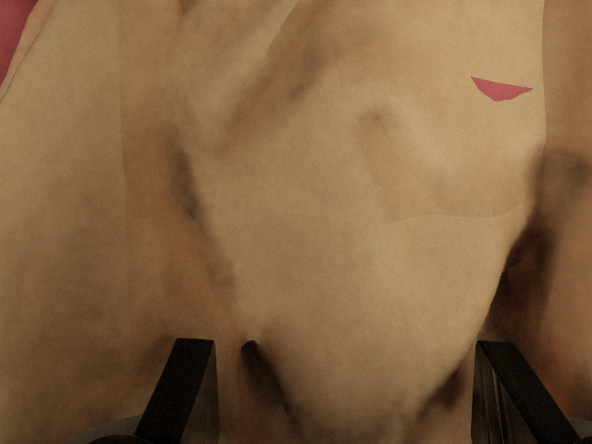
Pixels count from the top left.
Question: Looking at this photo, what's the depth of the spot at column 438, row 195?
(A) 120.0 cm (B) 59.3 cm (C) 29.3 cm (D) 14.5 cm
Answer: (D) 14.5 cm

Question: distance camera the spot at column 43, row 99
(A) 6.9 cm (B) 26.9 cm (C) 13.6 cm
Answer: (C) 13.6 cm

Question: Is distance camera to the spot at column 351, row 372 smaller than 6 cm?
(A) No (B) Yes
Answer: (A) No

Question: how far away is the spot at column 178, row 372 from the camera in this shot
(A) 8.6 cm (B) 12.6 cm (C) 27.1 cm (D) 18.5 cm
Answer: (B) 12.6 cm

